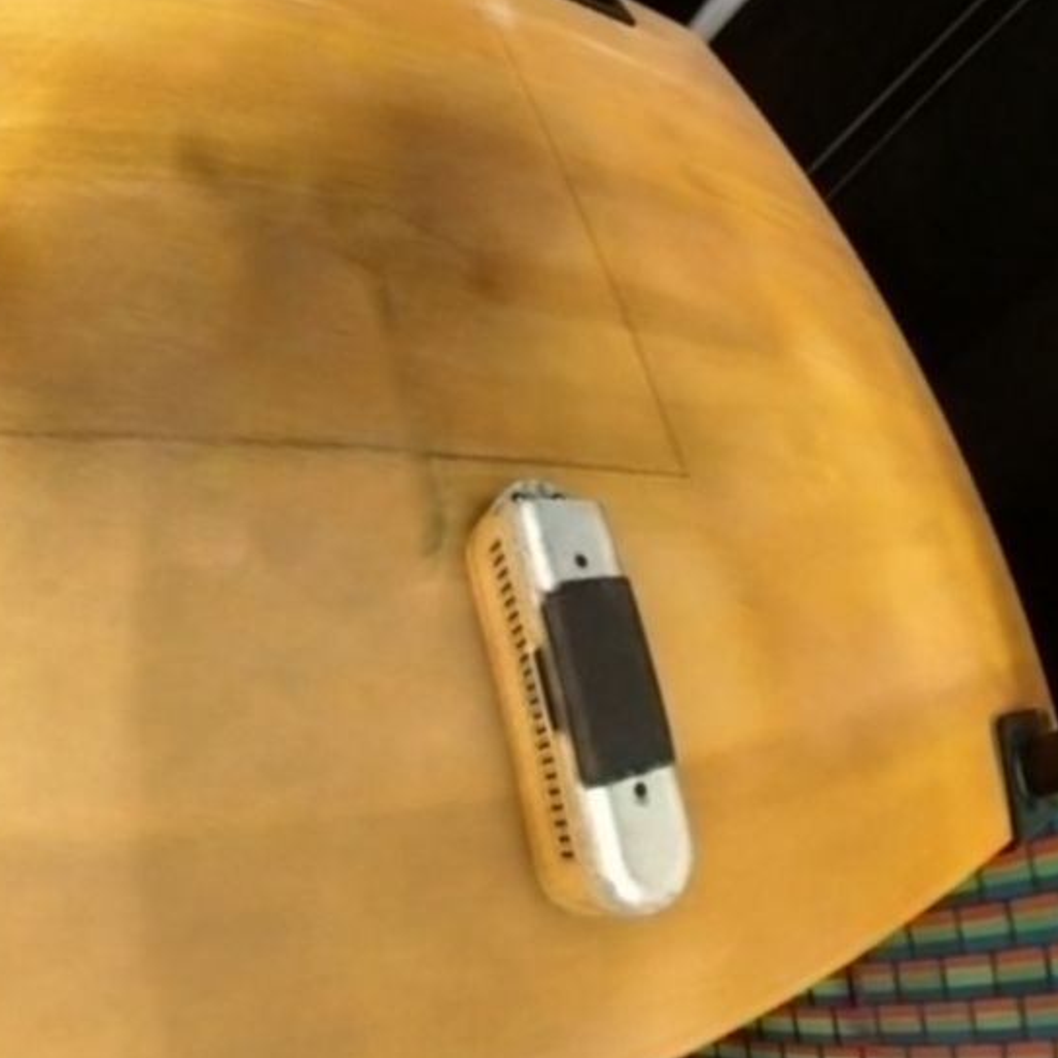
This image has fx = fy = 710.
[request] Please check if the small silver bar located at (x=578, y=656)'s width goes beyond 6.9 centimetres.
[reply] no
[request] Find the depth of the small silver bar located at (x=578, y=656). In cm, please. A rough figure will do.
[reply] I'd estimate 12 centimetres.
